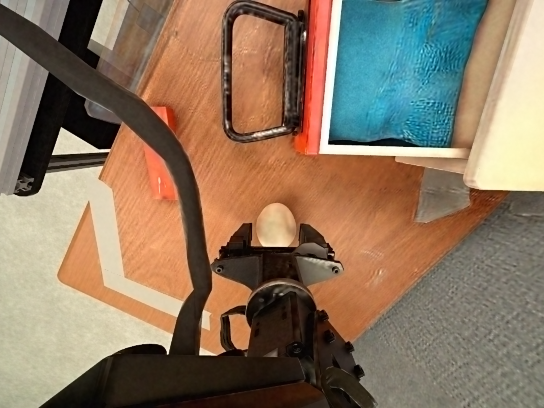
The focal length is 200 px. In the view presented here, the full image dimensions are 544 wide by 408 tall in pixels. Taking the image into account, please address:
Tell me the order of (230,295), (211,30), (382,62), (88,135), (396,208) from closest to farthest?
(382,62)
(211,30)
(396,208)
(230,295)
(88,135)

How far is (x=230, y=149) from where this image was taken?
21.5 cm

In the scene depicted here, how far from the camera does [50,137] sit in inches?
10.05

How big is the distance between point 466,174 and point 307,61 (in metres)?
0.127

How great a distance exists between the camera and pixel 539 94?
104 mm

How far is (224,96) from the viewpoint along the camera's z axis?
16.2 centimetres

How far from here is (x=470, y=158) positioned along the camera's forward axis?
0.399ft

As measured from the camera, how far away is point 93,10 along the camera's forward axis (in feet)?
0.714

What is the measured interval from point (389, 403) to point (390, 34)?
358 millimetres

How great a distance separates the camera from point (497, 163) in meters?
0.115

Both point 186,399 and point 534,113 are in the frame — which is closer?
point 186,399

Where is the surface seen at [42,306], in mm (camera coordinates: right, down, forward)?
(-1270, 568, 1134)

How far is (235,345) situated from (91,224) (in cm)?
25.3

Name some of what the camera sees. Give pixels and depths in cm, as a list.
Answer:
- drawer (304, 32): 13.4 cm
- beige egg (268, 223): 20.3 cm

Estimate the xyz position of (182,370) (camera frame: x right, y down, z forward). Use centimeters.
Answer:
(-0.7, 1.3, 1.5)

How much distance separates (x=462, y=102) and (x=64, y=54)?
212 mm

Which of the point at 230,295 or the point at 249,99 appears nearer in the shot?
the point at 249,99

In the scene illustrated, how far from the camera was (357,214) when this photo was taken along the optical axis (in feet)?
0.770
